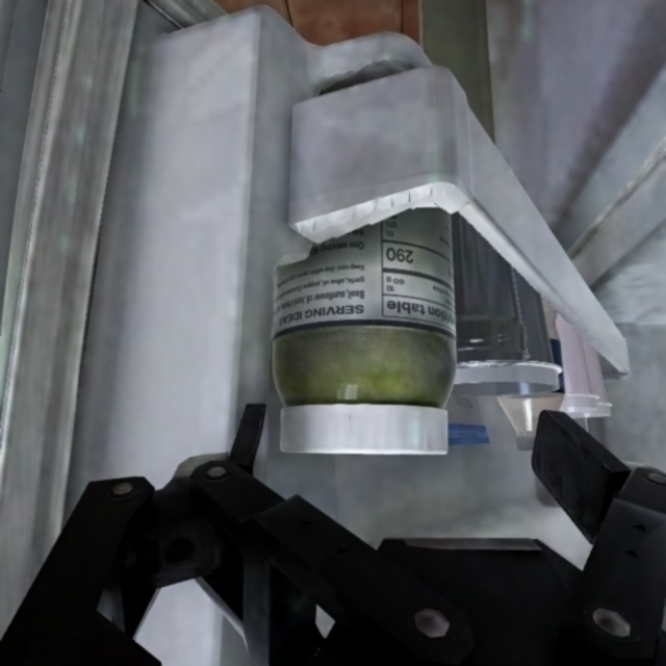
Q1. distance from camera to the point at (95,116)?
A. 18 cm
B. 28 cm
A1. A. 18 cm

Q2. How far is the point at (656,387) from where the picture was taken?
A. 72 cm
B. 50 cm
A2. A. 72 cm

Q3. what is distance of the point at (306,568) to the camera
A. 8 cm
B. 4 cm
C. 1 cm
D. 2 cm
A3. A. 8 cm

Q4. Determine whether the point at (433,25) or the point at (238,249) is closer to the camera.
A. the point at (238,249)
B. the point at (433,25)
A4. A. the point at (238,249)

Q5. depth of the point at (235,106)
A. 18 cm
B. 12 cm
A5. A. 18 cm

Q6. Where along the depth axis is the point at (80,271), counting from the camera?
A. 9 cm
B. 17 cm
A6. B. 17 cm

